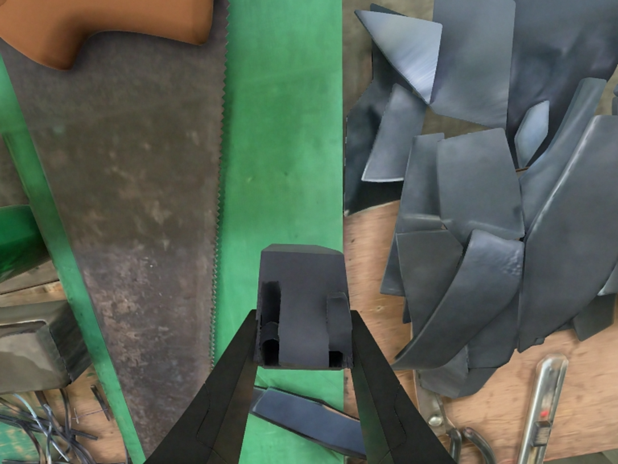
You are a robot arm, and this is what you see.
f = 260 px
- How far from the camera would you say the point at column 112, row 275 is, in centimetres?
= 20.4
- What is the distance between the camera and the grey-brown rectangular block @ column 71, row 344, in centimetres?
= 21.5
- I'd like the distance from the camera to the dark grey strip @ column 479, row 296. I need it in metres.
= 0.159
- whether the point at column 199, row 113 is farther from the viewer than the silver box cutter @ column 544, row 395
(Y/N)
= N
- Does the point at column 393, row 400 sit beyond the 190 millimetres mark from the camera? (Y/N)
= N
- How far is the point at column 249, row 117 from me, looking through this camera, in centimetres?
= 17.4
